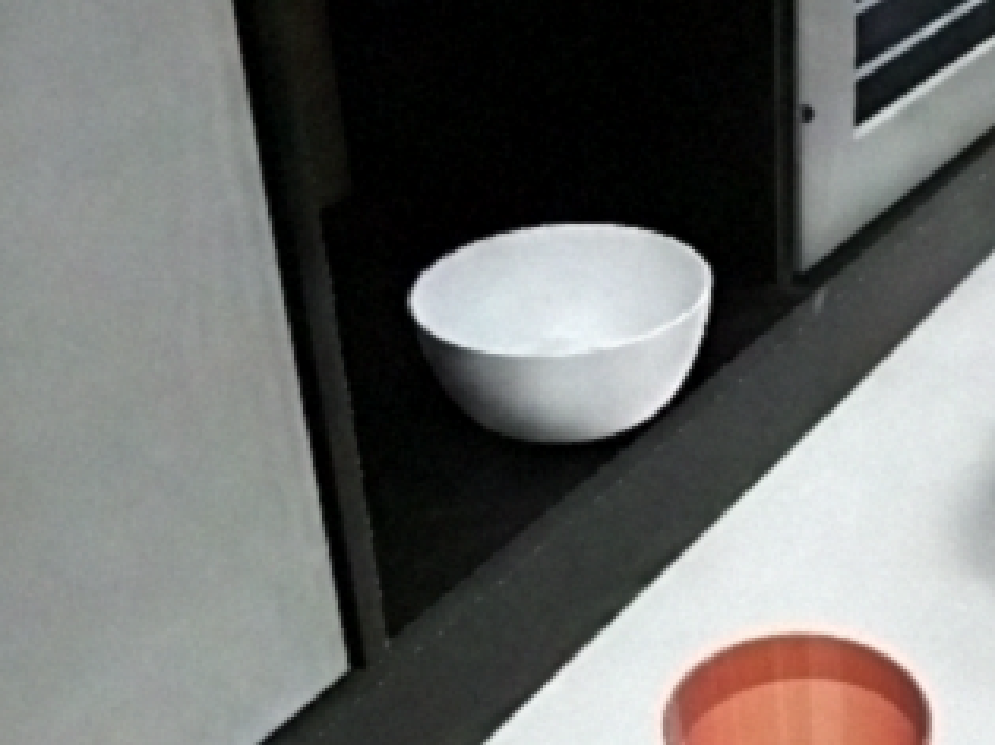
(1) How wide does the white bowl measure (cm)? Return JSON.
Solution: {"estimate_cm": 10.7}
